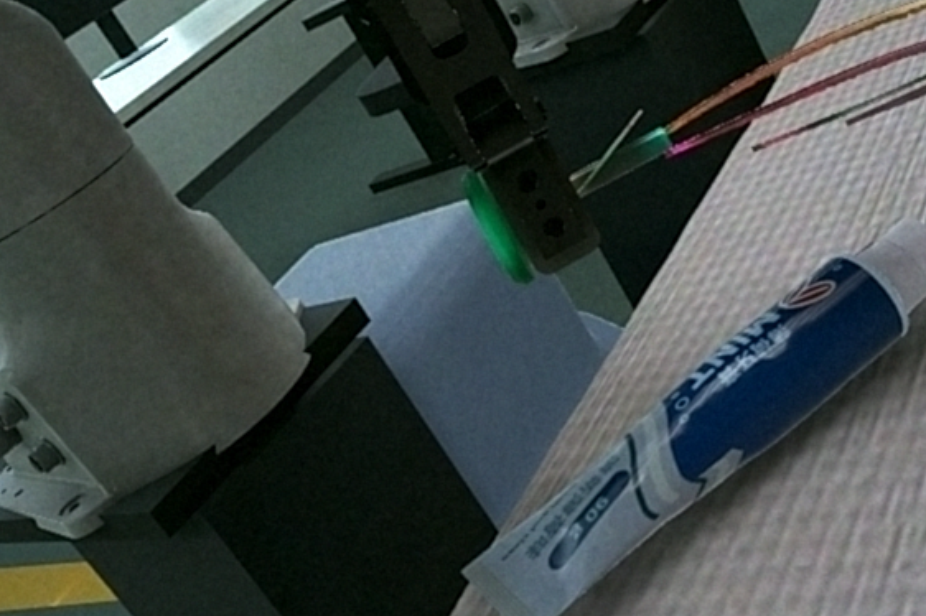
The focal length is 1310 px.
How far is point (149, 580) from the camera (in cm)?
69.5
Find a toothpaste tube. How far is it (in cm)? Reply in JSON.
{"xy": [714, 415], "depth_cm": 41.0}
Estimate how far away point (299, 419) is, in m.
0.670
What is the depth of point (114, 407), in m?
0.631
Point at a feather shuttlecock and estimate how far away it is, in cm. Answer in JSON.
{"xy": [582, 183], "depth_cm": 40.6}
